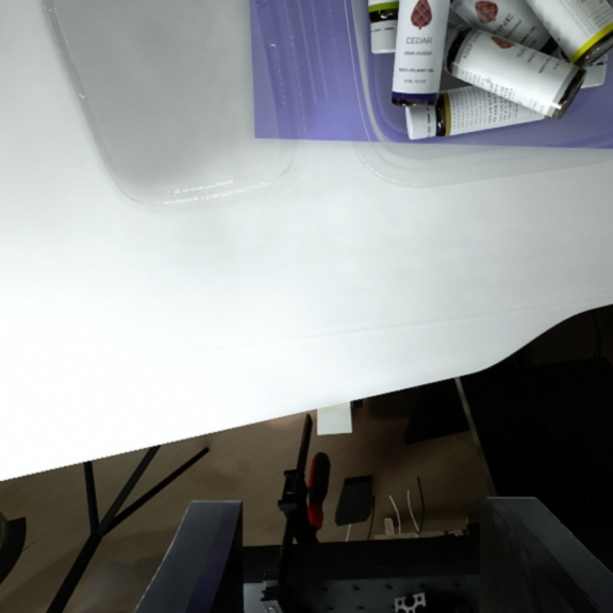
- wrist image vertical delta from the gripper axis to the white bottle at (431, 26): up: 15.7 centimeters
- wrist image vertical delta from the gripper axis to the surface at (294, 564): down: 23.7 centimeters
- wrist image vertical delta from the gripper axis to the surface at (332, 110): up: 13.9 centimeters
- wrist image vertical delta from the gripper axis to the surface at (438, 569): down: 22.2 centimeters
- distance from camera to the white bottle at (431, 26): 22.5 centimeters
- required lateral move for the white bottle at (431, 26): right
- L/R offset from the fingertips to the surface at (438, 569): right: 10.8 centimeters
